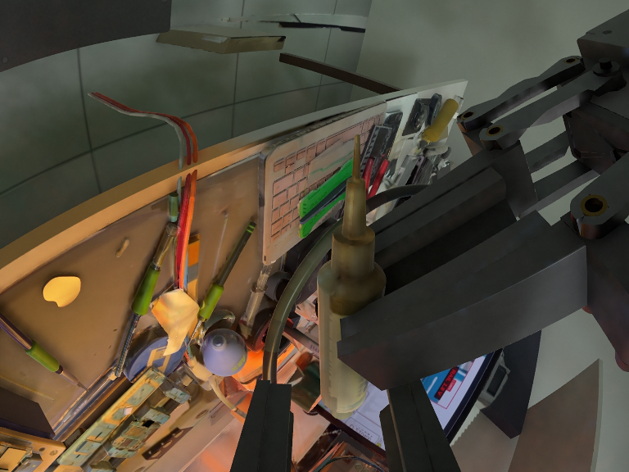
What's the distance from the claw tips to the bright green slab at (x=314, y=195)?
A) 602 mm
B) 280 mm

B

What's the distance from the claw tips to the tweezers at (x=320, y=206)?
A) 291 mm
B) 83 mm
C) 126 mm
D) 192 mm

A

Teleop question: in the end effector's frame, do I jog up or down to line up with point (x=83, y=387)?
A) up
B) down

B

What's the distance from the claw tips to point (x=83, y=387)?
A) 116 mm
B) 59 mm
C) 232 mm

C

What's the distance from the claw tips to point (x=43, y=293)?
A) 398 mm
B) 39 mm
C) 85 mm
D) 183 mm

D

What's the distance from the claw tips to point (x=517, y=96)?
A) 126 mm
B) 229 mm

A

